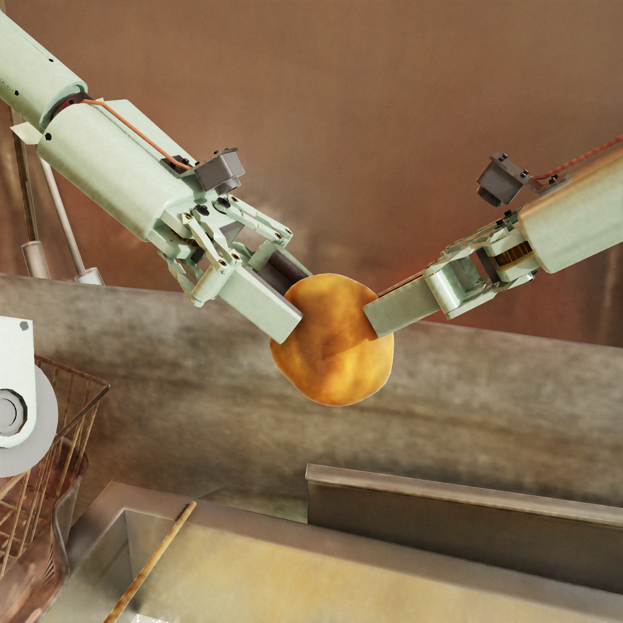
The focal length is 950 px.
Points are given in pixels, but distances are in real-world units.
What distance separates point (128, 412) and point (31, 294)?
0.160 m

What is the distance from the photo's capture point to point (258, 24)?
0.958m

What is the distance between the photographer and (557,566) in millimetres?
904

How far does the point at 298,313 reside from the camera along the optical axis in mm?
610

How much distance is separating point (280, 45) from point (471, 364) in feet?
1.223

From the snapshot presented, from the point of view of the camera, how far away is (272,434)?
97.4cm

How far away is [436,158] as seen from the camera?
95.8 cm

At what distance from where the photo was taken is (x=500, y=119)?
920 mm

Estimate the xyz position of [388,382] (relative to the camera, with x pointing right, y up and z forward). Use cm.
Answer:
(7.3, -6.8, 91.2)

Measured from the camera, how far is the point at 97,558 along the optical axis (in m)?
0.929

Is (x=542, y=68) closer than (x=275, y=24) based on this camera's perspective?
Yes

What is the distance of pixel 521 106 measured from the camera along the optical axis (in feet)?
2.978

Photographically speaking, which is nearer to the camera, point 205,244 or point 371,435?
point 205,244

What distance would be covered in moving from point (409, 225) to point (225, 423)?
0.926ft

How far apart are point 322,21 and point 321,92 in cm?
7.0

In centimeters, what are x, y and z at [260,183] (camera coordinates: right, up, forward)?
(-5.5, 13.9, 103.6)

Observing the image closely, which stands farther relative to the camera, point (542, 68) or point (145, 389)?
point (145, 389)
